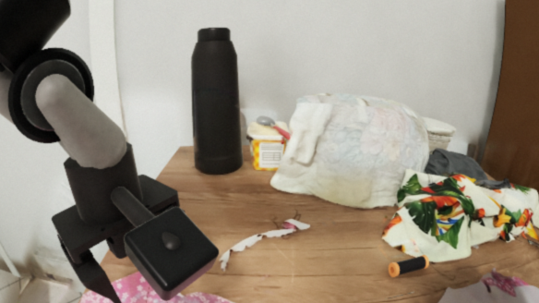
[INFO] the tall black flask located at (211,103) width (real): 9.7 cm
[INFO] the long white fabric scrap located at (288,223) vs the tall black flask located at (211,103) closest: the long white fabric scrap
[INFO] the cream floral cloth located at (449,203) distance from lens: 34.8 cm
